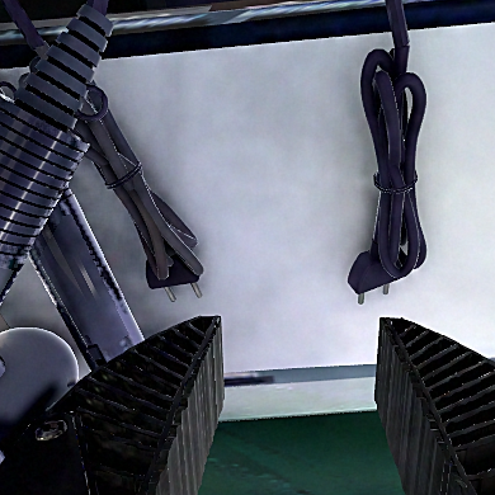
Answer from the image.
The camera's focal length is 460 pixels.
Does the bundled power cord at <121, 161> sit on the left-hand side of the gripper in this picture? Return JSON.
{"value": true}
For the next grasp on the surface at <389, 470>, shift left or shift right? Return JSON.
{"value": "right"}
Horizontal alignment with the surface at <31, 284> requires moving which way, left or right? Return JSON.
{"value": "left"}
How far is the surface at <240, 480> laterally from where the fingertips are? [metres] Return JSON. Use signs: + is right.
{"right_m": -0.056}
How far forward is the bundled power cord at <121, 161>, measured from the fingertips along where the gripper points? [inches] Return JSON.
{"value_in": 5.0}
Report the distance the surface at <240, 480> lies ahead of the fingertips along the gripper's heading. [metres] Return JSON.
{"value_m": 0.273}
